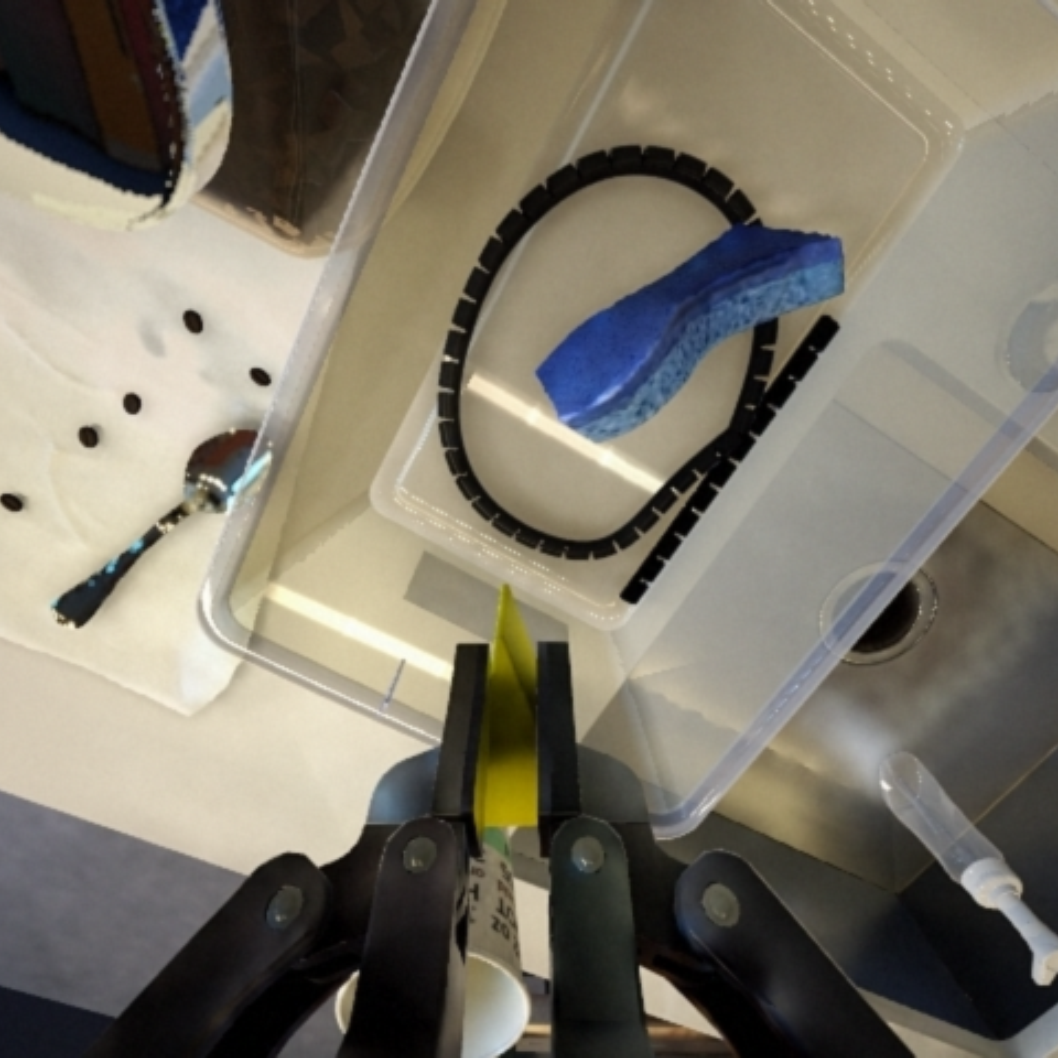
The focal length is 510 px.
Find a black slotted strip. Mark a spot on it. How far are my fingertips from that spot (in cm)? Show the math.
Where the fingertips would meet: pixel (515, 667), depth ≈ 12.1 cm
Black slotted strip: pixel (697, 501), depth ≈ 26.1 cm
Ahead = object depth - fingertip depth = 26.1 - 12.1 = 14.0 cm
Right of the fingertips ≈ 8.8 cm
Down from the fingertips ≈ -4.6 cm
Straight-line distance = sqrt(ahead^2 + right^2 + down^2) = sqrt(14.0^2 + 8.8^2 + (-4.6)^2) = 17.2 cm
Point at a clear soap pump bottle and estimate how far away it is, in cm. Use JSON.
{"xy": [918, 812], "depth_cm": 50.9}
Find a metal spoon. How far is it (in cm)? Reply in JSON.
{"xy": [217, 468], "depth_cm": 25.7}
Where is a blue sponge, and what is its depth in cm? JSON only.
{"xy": [594, 384], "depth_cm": 19.1}
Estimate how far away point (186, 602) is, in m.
0.283
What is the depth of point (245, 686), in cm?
30.5
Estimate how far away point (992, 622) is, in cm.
50.7
